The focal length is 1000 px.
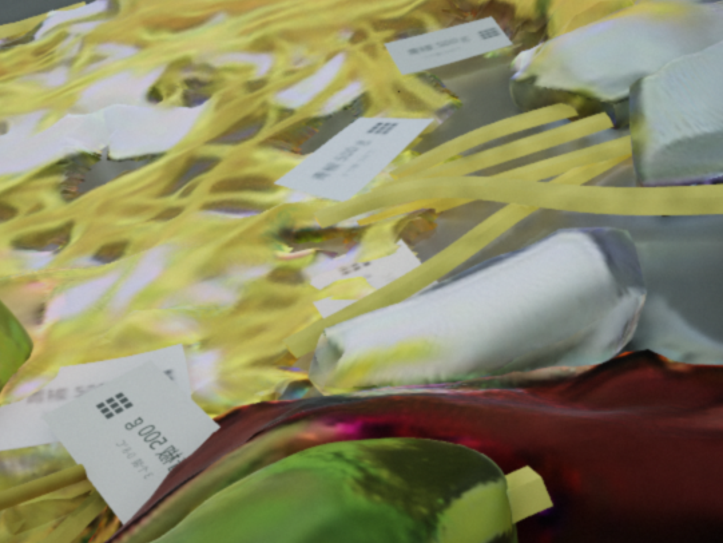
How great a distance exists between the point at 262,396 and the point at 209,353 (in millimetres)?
28

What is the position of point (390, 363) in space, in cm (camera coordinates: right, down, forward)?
(1.0, 3.1, 34.0)

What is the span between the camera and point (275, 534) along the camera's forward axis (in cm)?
21.3

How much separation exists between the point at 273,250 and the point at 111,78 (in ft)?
0.907

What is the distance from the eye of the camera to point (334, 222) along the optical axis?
463mm

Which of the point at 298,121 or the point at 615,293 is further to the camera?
the point at 298,121

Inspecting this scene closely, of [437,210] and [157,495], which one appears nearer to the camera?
[157,495]

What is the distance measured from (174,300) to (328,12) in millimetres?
334

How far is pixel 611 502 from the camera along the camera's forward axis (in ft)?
0.887

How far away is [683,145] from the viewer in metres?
0.442

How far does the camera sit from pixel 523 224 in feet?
1.489

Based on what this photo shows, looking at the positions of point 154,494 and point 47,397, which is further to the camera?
point 47,397

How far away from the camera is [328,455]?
9.29 inches

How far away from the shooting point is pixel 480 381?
325mm

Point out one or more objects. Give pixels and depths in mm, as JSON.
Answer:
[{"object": "white label", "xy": [106, 446], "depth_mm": 317}]

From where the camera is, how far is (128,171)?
56.3 cm

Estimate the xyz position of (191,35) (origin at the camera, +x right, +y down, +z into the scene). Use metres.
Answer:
(-0.121, -0.169, 0.711)

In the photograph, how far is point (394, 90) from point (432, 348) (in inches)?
11.03
